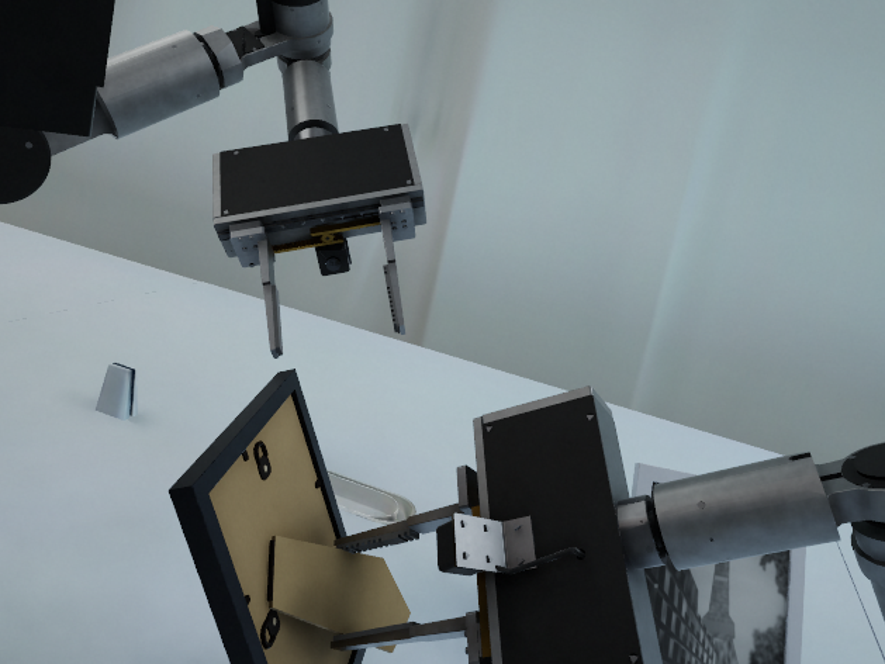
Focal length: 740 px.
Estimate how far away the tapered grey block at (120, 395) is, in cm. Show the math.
True size ≈ 6.4 cm
Edges: (114, 417), (129, 367)
Apparent size = sqrt((129 - 114)^2 + (417 - 367)^2) = 52 px
Depth = focal length * true size / apparent size = 740 * 6.4 / 52 = 91.1 cm
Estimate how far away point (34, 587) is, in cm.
59.1
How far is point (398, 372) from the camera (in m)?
1.28
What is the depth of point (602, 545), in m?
0.38
